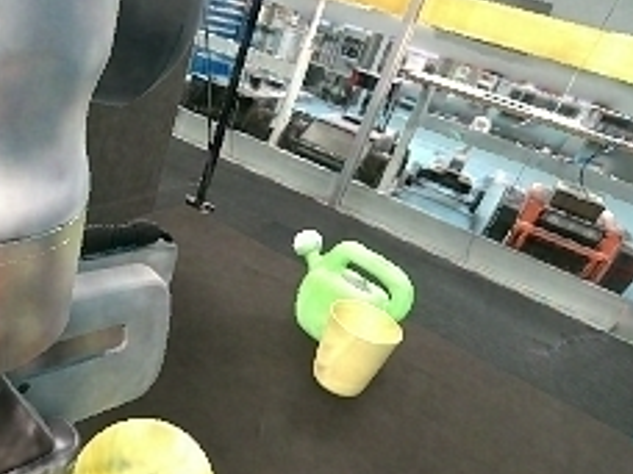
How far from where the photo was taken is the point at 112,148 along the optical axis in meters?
1.646

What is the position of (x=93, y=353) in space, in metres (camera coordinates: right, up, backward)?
(-0.095, -0.049, -0.200)

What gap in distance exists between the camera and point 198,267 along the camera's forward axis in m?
0.697

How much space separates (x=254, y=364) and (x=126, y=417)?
16.6 cm

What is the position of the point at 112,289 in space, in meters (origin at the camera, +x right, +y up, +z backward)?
(-0.081, -0.021, -0.190)

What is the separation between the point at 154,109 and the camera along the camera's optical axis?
1770 mm

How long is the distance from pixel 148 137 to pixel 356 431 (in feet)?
5.053

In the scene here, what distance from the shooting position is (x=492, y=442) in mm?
596

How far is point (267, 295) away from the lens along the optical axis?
2.297 feet

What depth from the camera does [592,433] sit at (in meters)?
0.693

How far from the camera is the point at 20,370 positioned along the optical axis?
173mm

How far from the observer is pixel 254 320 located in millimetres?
631

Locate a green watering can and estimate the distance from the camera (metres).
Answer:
(323, 286), 0.623 metres
